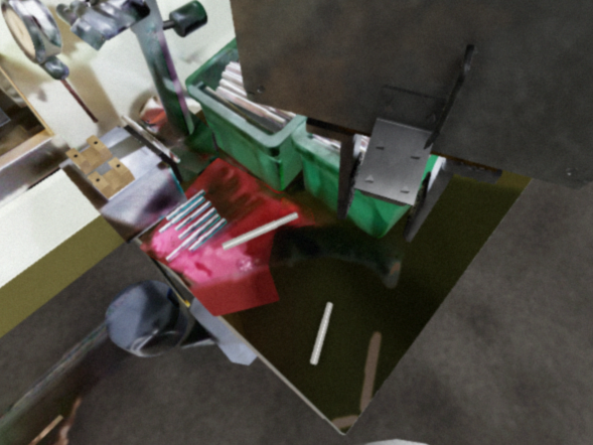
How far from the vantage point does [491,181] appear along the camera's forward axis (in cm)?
18.9

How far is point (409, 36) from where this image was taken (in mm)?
141

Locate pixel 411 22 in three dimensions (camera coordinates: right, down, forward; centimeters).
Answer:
(4.1, -7.1, 13.7)

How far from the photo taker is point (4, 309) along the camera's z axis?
120.9cm

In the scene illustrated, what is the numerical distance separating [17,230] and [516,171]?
0.684 metres

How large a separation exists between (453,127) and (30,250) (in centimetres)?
70.2

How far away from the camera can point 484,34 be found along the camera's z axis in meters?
0.131

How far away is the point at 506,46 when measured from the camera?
5.17 inches

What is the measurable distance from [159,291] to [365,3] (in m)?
1.200

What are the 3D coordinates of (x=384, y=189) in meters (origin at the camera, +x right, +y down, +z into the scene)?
(0.039, -0.015, 0.170)

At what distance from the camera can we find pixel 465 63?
0.132 metres

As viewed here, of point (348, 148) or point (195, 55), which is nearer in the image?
point (348, 148)

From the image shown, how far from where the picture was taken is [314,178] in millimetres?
582

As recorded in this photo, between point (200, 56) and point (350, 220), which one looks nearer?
point (350, 220)

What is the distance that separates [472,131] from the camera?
165mm

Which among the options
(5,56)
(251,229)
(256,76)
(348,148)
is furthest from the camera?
(251,229)

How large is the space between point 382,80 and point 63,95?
528 mm
